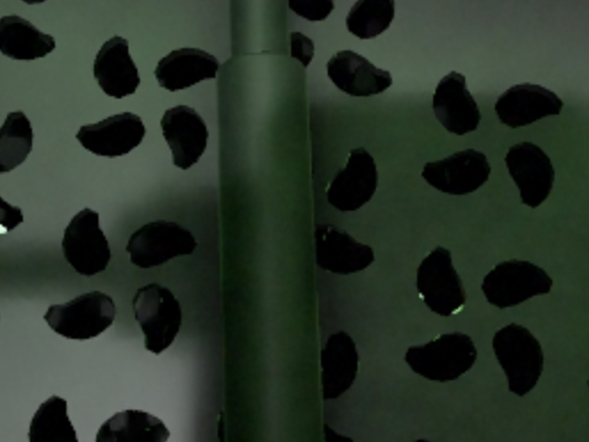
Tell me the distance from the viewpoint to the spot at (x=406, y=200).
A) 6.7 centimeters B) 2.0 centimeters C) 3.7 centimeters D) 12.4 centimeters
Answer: D)
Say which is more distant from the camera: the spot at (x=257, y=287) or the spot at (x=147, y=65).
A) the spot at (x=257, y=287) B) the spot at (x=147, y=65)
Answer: B)
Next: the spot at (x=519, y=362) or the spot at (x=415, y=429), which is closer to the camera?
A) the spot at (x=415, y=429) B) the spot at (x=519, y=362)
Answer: A)
